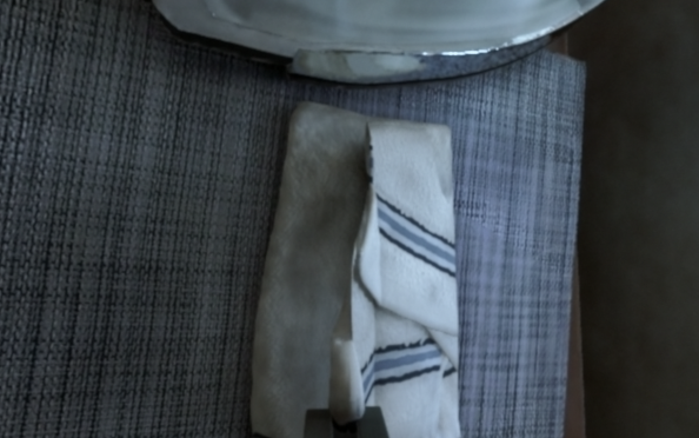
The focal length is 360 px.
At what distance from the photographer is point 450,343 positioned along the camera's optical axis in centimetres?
19.2

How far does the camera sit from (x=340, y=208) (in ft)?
0.55

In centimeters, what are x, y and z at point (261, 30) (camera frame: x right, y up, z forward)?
(-3.2, 6.7, 12.0)

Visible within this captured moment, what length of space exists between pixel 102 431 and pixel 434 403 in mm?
147

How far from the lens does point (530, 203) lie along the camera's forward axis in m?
0.22

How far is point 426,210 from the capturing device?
6.99 inches

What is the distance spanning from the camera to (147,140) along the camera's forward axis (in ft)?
0.46

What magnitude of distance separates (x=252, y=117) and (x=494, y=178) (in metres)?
0.14

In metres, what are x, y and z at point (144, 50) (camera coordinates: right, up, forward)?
(-0.087, 0.071, 0.139)

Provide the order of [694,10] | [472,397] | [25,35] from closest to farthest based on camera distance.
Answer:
1. [25,35]
2. [472,397]
3. [694,10]

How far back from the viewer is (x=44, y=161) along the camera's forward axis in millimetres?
128

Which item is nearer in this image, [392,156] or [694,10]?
[392,156]

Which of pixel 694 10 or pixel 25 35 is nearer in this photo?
pixel 25 35

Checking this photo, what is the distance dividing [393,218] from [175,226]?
3.69 inches

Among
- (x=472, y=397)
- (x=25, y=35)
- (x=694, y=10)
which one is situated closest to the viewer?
(x=25, y=35)

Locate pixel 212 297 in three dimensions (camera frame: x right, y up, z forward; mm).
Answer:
(-61, -32, 153)

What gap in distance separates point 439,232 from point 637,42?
229 millimetres

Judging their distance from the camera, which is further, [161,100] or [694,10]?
[694,10]

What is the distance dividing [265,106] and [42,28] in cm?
8.8

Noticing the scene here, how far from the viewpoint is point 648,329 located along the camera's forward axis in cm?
28.0

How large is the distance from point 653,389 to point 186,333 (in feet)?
1.04

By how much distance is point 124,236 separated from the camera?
0.14 meters

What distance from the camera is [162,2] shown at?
10.6 centimetres
